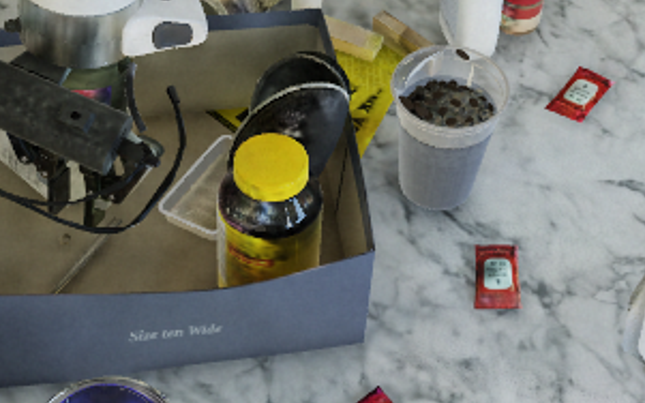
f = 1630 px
how about pixel (508, 43), is it farther than 10 feet from the camera
nope
I want to know how far the small red packet at (491, 279) is from the camera. Give it in feet. Digits only.
4.4
What's the camera depth reading for pixel (110, 239)? Give it in feet. Digits only.
4.4
For this image, determine the depth of pixel (356, 273). Give it in feet. Digits only.
4.0
Depth check: which is nearer the camera, pixel (114, 296) or pixel (228, 78)?
pixel (114, 296)
Quick check: how far is the small red packet at (491, 279) from pixel (508, 43)? Give it in feet. Digits only.
1.0
Estimate the camera's range to pixel (170, 386). Give it in feet. Digits only.
4.2
Taking depth into account, what's the distance between pixel (228, 78) and pixel (170, 386)? Give it in feet. Digits only.
1.0
